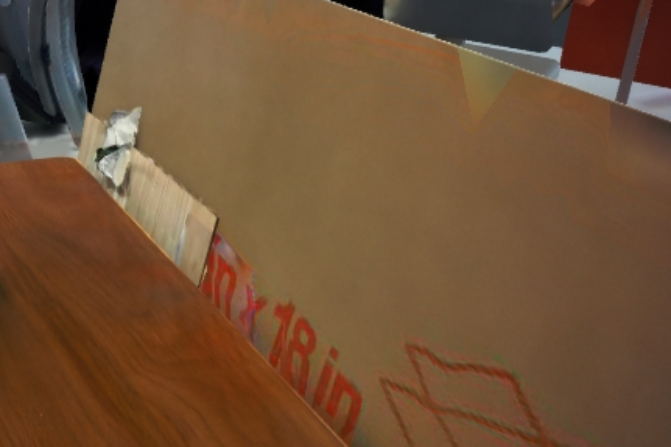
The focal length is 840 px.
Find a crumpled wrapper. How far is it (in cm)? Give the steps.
Position in the image: (122, 122)
Endpoints: (106, 175), (125, 112)
Span in the image = √((125 - 106)² + (175 - 112)²) = 66 px
Real span ≈ 4.9 cm
Depth = focal length · real span / span in the image = 840 · 4.9 / 66 = 62.4 cm
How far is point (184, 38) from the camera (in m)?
0.54
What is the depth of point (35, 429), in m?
0.35
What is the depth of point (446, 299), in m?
0.34
